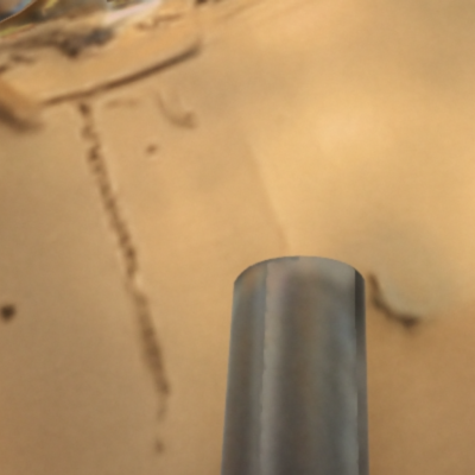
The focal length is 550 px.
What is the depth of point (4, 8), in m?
0.237
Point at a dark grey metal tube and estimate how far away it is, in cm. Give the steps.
Position in the image: (289, 397)
Edges: (228, 365), (366, 365)
Apparent span = 366 − 228 = 138 px
Real span ≈ 2.4 cm
Distance = focal length × real span / apparent span = 550 × 2.4 / 138 = 9.6 cm
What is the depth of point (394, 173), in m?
0.214
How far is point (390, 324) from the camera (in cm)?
18.9
